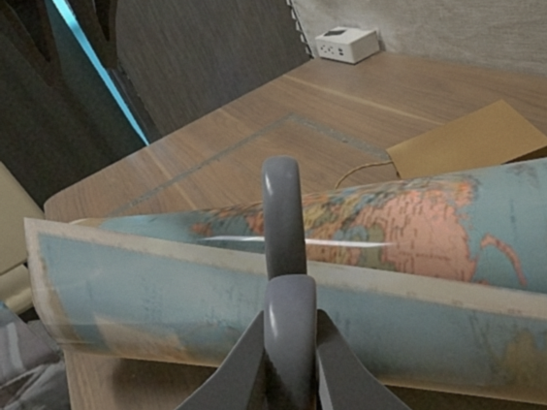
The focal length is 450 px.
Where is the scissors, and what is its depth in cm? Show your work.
Location: (295, 285)
Edges: (263, 316), (317, 315)
Size in the image = √((317 − 263)² + (316 − 315)²) = 54 px
True size ≈ 1.1 cm
Depth = focal length × true size / size in the image = 450 × 1.1 / 54 = 9.2 cm
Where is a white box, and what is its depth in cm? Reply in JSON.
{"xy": [365, 45], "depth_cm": 93.5}
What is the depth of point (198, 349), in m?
0.338
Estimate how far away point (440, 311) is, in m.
0.246
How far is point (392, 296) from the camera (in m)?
0.254
